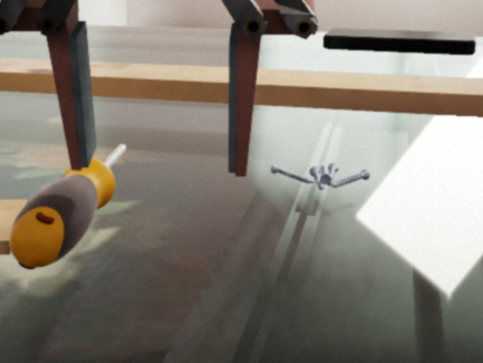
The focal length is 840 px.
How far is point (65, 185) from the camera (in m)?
0.398
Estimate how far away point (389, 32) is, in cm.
104.1
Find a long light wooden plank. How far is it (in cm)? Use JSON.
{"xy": [398, 93], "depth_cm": 67.6}
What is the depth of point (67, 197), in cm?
38.6
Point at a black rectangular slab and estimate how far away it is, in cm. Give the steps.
Location: (344, 38)
Endpoints: (323, 37), (476, 44)
Apparent span = sqrt((476 - 323)^2 + (44 - 37)^2) = 153 px
Actual span: about 17.3 cm
Depth = focal length * actual span / apparent span = 840 * 17.3 / 153 = 95.0 cm
